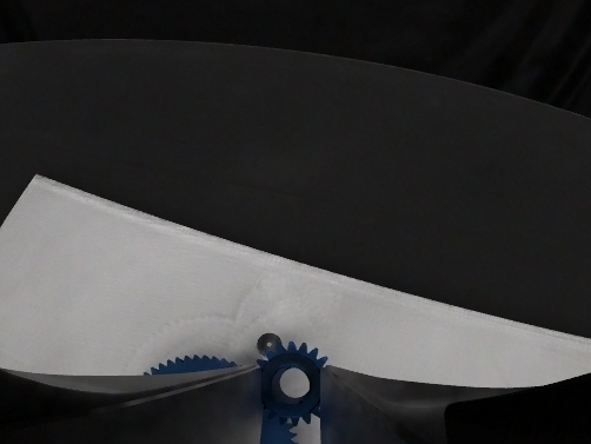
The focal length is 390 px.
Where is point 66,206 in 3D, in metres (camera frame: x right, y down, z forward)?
(-0.111, -0.007, 0.166)

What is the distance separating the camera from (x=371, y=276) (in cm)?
15.2

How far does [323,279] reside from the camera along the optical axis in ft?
0.477

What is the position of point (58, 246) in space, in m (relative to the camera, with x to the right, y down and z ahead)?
(-0.108, 0.012, 0.155)

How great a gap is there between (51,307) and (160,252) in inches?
2.18

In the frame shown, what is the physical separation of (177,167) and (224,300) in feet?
0.249

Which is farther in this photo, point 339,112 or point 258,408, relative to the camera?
point 339,112

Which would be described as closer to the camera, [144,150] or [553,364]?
[553,364]

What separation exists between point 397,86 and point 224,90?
0.100 m

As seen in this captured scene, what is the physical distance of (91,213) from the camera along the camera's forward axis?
0.164 metres

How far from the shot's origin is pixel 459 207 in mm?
167

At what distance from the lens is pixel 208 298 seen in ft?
0.468

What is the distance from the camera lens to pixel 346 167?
0.180m

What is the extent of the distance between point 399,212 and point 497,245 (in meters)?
0.047

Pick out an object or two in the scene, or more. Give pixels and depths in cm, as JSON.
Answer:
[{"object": "small blue gear", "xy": [279, 402], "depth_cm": 8.1}]

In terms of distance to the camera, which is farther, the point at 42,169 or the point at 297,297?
the point at 42,169

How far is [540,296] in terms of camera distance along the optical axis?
14.3cm

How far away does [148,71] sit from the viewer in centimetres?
22.6
